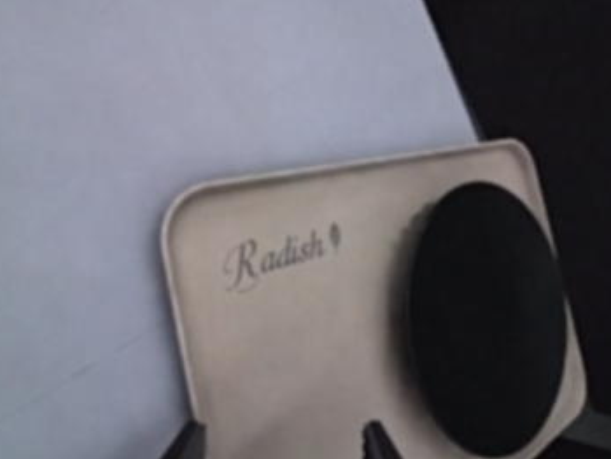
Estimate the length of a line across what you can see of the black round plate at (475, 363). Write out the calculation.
Actual span ≈ 20.5 cm
Edge pixels: (485, 182), (485, 458)
Span in the image = 458 - 182 = 276 px
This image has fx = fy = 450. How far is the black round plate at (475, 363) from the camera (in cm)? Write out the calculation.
Distance = focal length × actual span / span in the image = 450 × 20.5 / 276 = 33.4 cm
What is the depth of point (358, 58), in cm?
35.3
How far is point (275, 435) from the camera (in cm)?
25.8
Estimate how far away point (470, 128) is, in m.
0.42
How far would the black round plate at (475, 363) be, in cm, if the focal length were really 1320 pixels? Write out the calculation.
Distance = focal length × actual span / span in the image = 1320 × 20.5 / 276 = 98.0 cm
